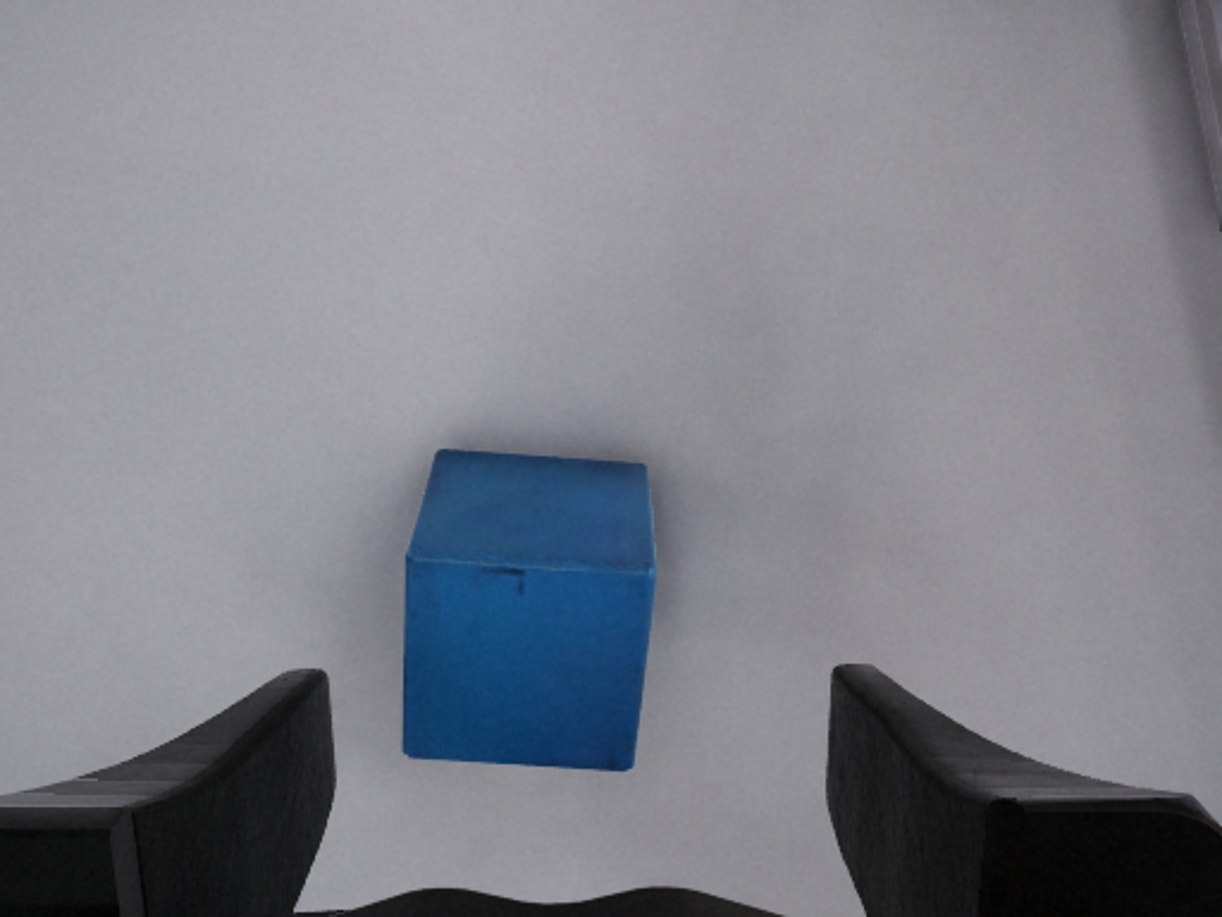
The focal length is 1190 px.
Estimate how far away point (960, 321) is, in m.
0.262
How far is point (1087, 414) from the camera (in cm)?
27.1
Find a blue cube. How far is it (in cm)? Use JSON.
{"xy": [547, 669], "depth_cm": 24.2}
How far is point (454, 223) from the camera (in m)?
0.253
